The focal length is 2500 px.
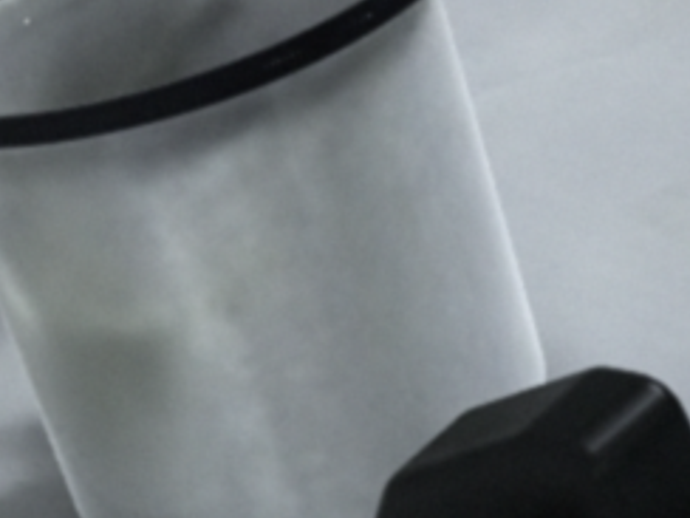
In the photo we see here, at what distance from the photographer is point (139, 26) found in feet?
1.38

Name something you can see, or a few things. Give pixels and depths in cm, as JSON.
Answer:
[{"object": "white mug", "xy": [238, 69], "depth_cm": 33.8}]

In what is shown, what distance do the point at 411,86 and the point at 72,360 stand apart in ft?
0.21

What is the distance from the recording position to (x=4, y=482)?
433 millimetres

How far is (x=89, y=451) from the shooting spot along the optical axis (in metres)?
0.38

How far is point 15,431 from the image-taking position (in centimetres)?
45.0

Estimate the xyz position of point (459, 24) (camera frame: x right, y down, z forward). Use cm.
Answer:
(2.6, -5.4, 57.6)

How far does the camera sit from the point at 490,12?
0.58 m

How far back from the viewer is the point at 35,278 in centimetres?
36.6

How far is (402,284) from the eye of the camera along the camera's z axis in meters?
0.36

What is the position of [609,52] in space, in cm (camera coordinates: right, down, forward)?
(5.6, -4.4, 53.4)

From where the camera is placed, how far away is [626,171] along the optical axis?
476mm
